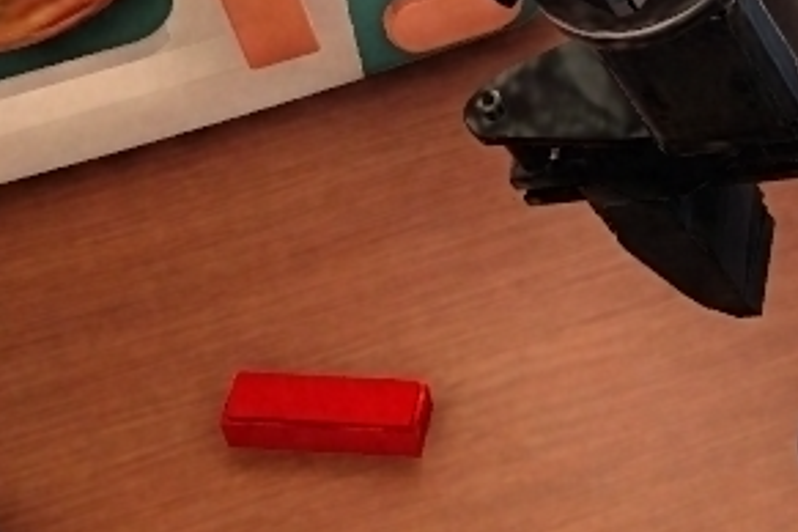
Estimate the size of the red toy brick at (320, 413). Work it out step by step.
Real size ≈ 4.9 cm
Endpoints: (224, 408), (430, 419)
Size in pixels = √((430 - 224)² + (419 - 408)²) = 206 px
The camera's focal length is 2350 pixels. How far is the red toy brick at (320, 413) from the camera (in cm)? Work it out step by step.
Depth = focal length × real size / size in pixels = 2350 × 4.9 / 206 = 55.9 cm
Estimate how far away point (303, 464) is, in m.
0.561
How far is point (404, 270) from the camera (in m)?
0.598
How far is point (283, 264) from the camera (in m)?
0.601
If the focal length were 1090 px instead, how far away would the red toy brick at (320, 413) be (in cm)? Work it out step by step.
Depth = focal length × real size / size in pixels = 1090 × 4.9 / 206 = 25.9 cm
